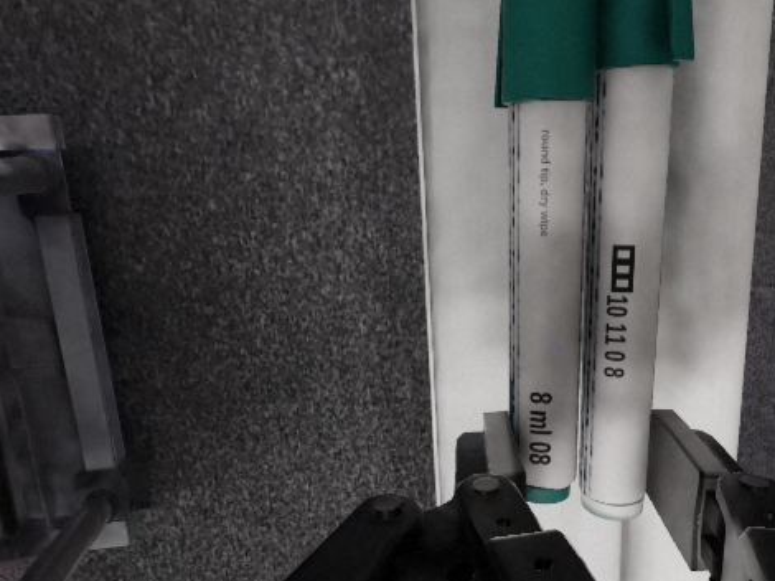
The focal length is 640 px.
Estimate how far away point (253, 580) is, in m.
1.071
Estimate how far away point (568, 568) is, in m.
0.088
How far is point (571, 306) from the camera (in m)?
0.144
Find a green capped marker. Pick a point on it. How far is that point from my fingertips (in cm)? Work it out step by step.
Where the fingertips would meet: at (575, 444), depth: about 16.6 cm
Green capped marker: at (637, 177), depth: about 13.7 cm
Forward = object depth - fingertip depth = 13.7 - 16.6 = -2.9 cm
Right of the fingertips: about 0.8 cm
Down from the fingertips: about -6.2 cm
Total distance = sqrt(forward^2 + right^2 + down^2) = sqrt((-2.9)^2 + 0.8^2 + (-6.2)^2) = 6.9 cm
